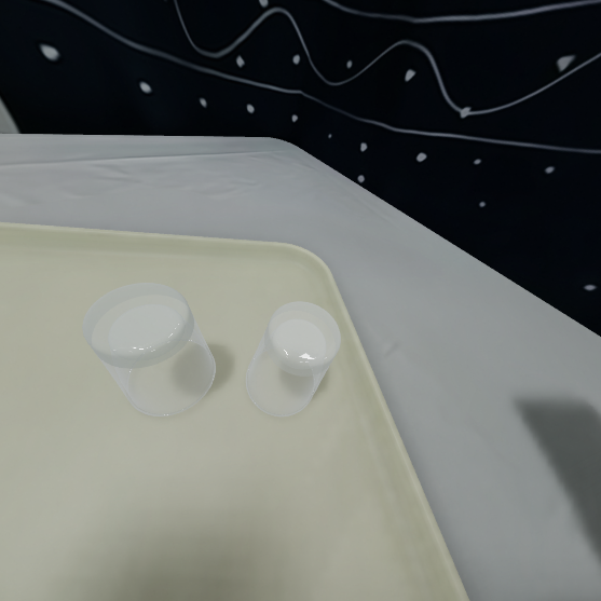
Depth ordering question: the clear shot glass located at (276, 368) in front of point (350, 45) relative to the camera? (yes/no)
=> yes
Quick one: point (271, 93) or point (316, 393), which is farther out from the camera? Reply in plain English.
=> Of the pair point (316, 393) and point (271, 93), the one farther out is point (271, 93).
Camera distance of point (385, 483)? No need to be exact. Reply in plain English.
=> From the lens, point (385, 483) is about 8 cm away.
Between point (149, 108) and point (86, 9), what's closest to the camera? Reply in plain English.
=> Of point (149, 108) and point (86, 9), the shallower in depth is point (86, 9).
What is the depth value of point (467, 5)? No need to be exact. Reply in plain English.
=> Point (467, 5) is at a depth of 20 cm.
